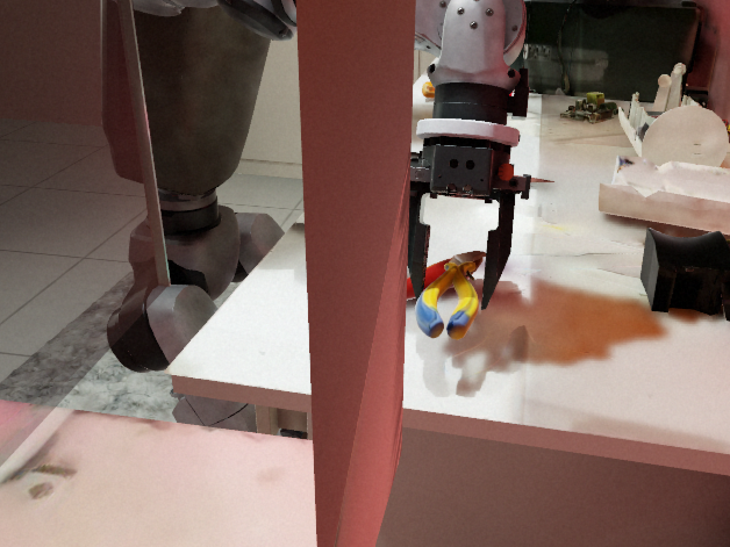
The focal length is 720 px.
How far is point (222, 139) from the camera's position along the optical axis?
842 millimetres

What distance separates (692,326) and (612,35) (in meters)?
0.721

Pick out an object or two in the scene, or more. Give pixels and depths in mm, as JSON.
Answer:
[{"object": "circuit board", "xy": [589, 113], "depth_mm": 1020}]

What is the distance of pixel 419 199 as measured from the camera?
457mm

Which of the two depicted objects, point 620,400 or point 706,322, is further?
point 706,322

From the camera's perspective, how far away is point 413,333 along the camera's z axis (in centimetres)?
51.0

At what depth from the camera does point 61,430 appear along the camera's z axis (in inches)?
15.78

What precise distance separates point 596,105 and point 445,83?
0.679 metres

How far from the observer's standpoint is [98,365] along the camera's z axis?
194.8cm

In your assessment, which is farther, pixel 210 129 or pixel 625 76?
pixel 625 76

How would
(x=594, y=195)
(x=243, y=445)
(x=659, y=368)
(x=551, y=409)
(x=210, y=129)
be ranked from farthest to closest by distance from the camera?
(x=210, y=129), (x=594, y=195), (x=659, y=368), (x=551, y=409), (x=243, y=445)

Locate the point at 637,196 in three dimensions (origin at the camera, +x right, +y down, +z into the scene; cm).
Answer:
(25.5, -7.2, 65.3)

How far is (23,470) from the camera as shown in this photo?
373 mm

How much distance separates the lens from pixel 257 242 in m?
1.030

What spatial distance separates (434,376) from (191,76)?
1.500 feet

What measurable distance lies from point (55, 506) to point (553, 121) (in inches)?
33.47

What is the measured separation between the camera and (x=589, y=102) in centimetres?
104.2

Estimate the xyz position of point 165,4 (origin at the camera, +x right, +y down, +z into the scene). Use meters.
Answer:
(-0.172, -0.234, 0.628)
